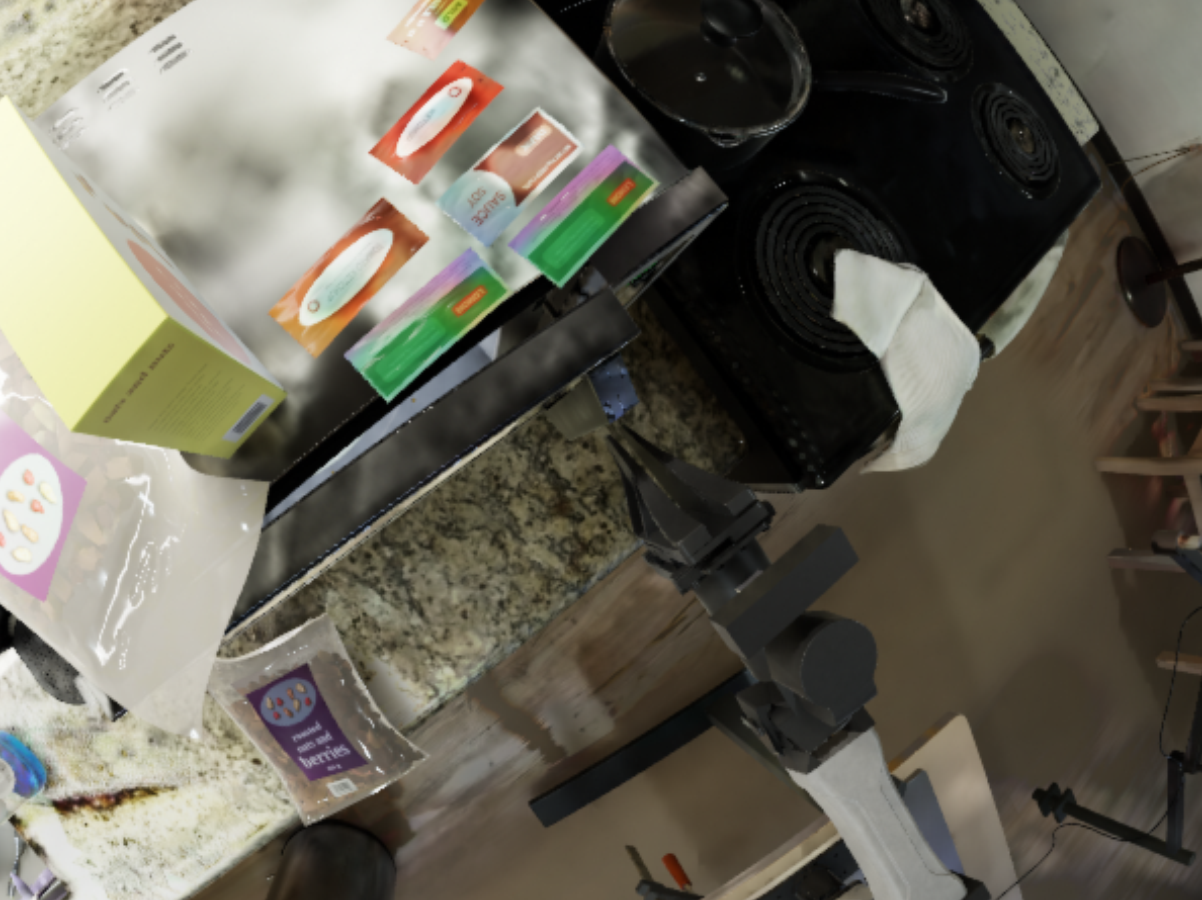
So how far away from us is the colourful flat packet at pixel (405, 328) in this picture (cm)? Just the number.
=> 33.0
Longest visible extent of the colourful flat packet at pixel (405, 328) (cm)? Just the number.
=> 8.8
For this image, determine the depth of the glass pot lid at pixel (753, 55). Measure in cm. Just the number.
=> 53.0
